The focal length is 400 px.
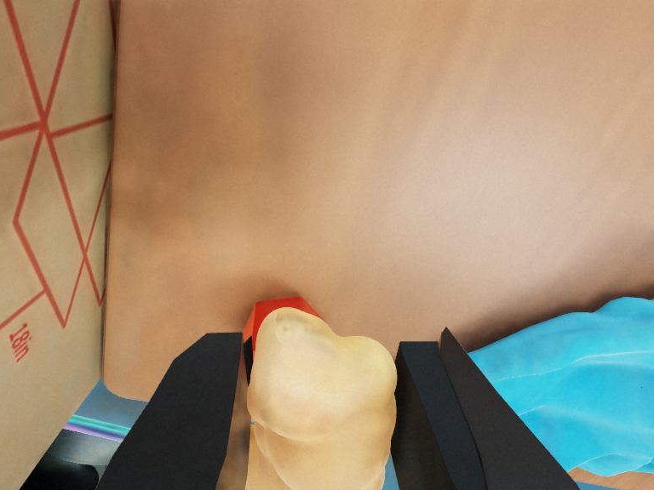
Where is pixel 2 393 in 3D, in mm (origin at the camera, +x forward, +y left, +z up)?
(105, 93, -42)

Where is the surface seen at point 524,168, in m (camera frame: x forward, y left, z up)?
(0.137, -0.062, 0.025)

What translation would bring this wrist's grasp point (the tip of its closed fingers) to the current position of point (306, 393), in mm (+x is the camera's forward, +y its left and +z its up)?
(-22, 1, 1)

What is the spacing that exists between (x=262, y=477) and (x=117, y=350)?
112 millimetres

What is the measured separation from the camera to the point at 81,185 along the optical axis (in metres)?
0.114

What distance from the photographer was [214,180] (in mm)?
129

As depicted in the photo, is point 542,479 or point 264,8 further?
point 264,8

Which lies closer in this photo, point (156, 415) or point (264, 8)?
point (156, 415)

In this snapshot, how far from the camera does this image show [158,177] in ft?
0.417

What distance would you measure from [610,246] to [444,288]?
58 millimetres

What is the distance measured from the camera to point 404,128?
12.6 cm

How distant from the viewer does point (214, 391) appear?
0.062 m

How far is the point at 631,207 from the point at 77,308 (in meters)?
0.195

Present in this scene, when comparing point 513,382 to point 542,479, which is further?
point 513,382

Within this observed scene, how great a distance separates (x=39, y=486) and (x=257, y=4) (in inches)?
30.72

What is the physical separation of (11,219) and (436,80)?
11.8cm

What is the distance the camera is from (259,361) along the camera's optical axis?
0.069 meters

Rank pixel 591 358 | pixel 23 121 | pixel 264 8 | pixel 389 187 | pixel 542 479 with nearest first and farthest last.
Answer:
1. pixel 542 479
2. pixel 23 121
3. pixel 264 8
4. pixel 389 187
5. pixel 591 358

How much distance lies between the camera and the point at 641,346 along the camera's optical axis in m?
0.143

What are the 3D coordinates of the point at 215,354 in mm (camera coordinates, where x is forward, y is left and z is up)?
(70, 20, -19)

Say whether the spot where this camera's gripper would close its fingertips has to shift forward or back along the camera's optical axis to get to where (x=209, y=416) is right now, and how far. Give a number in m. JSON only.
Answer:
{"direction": "back", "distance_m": 0.028}

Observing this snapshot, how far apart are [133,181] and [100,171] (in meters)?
0.011

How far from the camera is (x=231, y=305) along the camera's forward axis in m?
0.158

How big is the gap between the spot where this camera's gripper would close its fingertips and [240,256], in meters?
0.070

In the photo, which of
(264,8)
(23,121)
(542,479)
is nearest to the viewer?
(542,479)

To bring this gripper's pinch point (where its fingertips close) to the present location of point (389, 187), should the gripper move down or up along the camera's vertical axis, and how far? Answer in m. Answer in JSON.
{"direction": "up", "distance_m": 0.044}

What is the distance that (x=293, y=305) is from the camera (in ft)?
0.496
